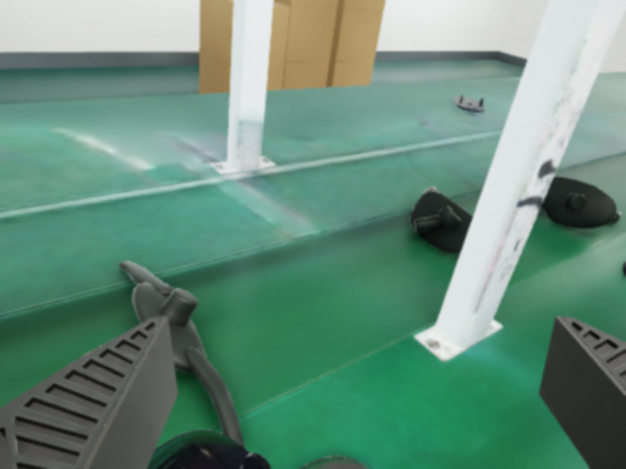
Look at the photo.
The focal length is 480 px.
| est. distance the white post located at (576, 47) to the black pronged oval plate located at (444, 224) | 33.8 cm |
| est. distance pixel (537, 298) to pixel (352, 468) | 36.0 cm |
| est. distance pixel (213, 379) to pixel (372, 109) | 97.3 cm |
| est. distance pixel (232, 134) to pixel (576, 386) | 72.2 cm |
